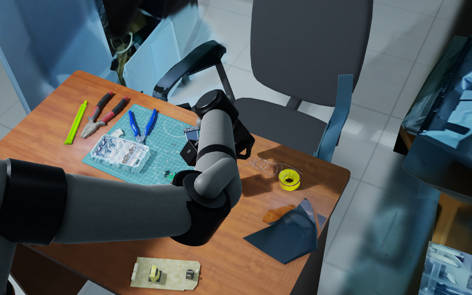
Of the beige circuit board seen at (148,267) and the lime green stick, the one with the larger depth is the lime green stick.
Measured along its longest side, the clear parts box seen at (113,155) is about 0.4 feet.
